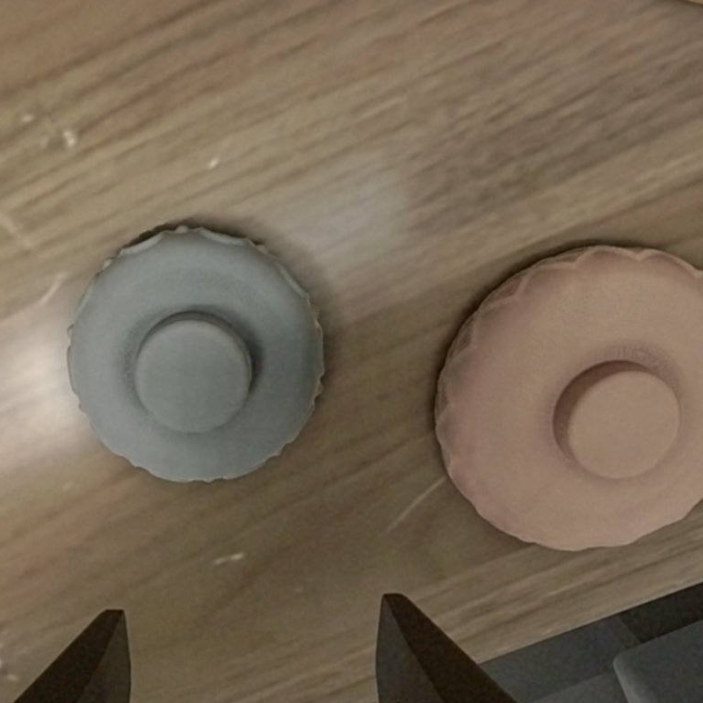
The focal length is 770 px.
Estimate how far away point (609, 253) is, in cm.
17.4
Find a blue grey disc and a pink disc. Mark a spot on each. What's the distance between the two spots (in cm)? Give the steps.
Blue grey disc: at (182, 316), depth ≈ 16.9 cm
Pink disc: at (587, 418), depth ≈ 17.2 cm
Difference in the image plane ≈ 9.3 cm
Depth difference = 17.2 − 16.9 = 0.3 cm
Straight-line distance = √(difference in the image plane² + depth difference²) = √(9.3² + 0.3²) = 9.3 cm
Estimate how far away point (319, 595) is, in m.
0.22
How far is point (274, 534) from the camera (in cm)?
21.0
